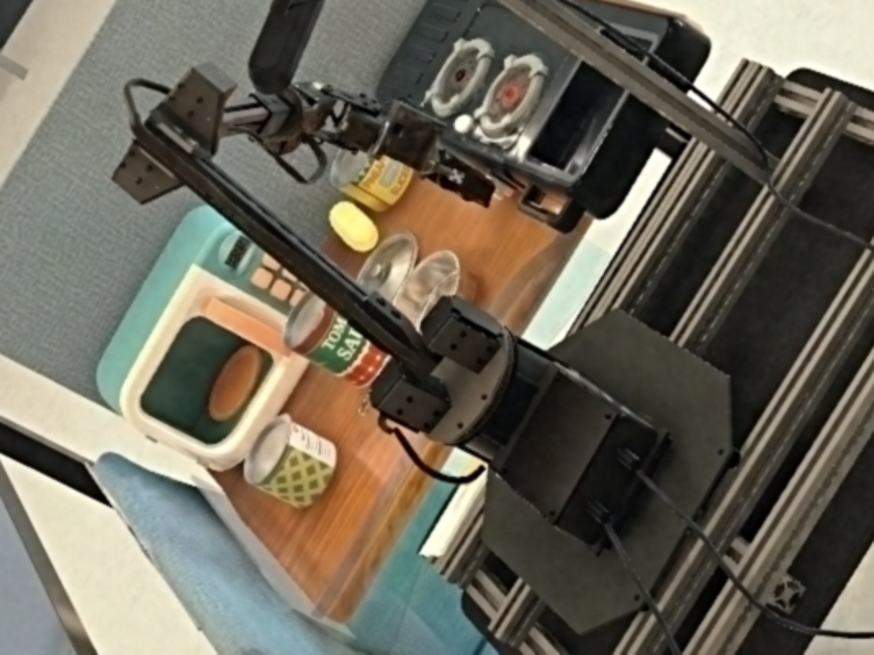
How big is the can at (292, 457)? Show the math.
Actual size ≈ 6.5 cm
Edges: (273, 495), (307, 429)
Apparent size = √((307 − 273)² + (495 − 429)²) = 74 px
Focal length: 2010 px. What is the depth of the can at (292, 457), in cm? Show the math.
Depth = focal length × actual size / apparent size = 2010 × 6.5 / 74 = 176.6 cm
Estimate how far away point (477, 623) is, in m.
1.528
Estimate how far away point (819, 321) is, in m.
1.393
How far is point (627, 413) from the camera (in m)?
1.347
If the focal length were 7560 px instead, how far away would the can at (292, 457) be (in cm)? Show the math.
Depth = focal length × actual size / apparent size = 7560 × 6.5 / 74 = 664.1 cm
